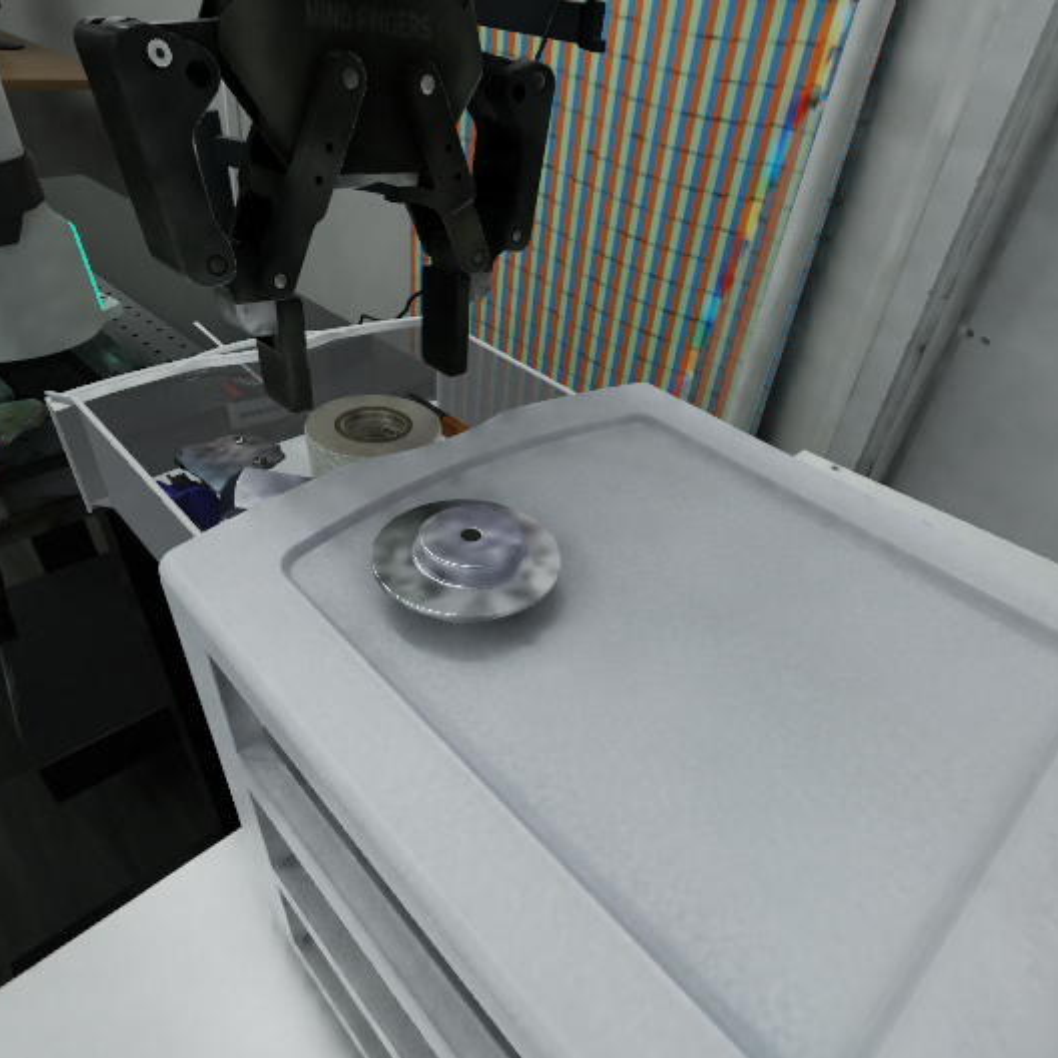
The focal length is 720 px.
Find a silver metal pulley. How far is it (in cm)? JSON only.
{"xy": [419, 564], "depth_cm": 16.4}
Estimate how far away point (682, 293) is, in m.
1.202
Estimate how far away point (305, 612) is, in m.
0.160
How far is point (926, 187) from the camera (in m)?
0.937
